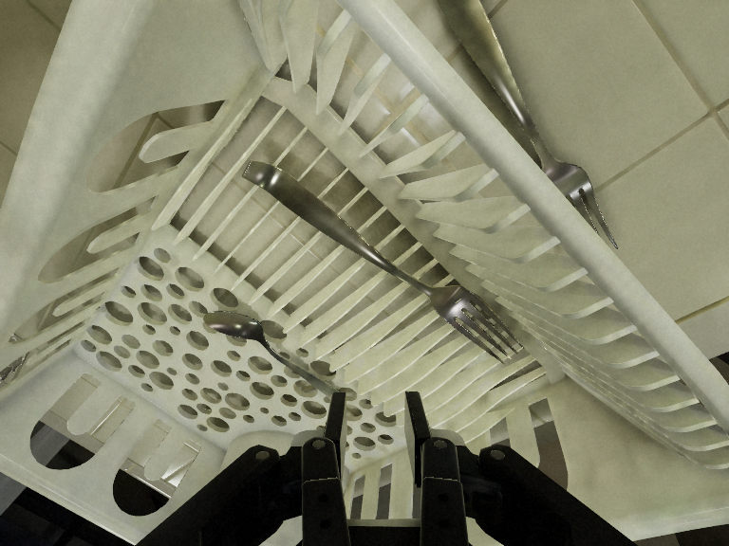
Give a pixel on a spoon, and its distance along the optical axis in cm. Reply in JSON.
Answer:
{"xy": [239, 326], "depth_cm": 32.6}

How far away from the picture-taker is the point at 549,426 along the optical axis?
1636 mm

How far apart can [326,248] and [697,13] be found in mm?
231

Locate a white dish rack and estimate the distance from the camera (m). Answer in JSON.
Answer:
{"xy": [106, 71], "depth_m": 0.136}

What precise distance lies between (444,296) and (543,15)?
160 mm

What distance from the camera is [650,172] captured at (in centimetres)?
22.3

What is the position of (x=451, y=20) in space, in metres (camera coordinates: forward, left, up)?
(0.200, -0.043, 0.124)

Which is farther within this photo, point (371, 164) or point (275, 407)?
point (275, 407)

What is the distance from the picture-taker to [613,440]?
0.795ft

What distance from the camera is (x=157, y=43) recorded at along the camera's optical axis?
0.14m

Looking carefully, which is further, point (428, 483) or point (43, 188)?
point (43, 188)

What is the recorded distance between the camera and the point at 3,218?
0.590 ft

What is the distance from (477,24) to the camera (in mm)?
197

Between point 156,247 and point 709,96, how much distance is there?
1.142ft

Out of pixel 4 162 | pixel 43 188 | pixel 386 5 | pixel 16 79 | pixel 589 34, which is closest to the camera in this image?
pixel 386 5

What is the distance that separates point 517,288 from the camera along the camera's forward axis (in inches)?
7.76

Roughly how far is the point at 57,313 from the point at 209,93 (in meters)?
0.20

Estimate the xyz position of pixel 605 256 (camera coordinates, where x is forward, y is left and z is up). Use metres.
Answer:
(0.138, -0.081, 0.006)

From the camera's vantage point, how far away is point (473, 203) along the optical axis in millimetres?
179

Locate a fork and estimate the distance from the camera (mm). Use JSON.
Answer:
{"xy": [475, 23], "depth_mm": 197}
